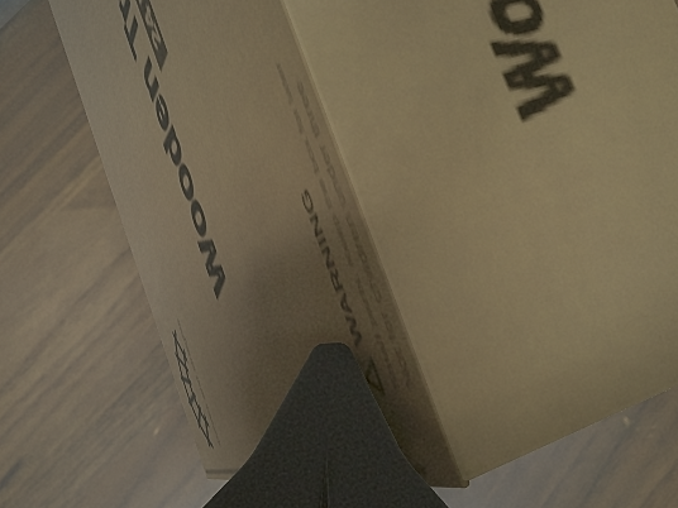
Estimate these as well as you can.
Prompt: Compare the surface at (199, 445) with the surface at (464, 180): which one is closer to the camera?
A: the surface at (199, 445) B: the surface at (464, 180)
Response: B

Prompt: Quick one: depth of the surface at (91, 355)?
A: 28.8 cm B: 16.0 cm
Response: A

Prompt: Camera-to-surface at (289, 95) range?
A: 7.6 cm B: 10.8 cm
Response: B

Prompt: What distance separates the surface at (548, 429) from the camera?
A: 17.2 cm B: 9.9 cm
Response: B

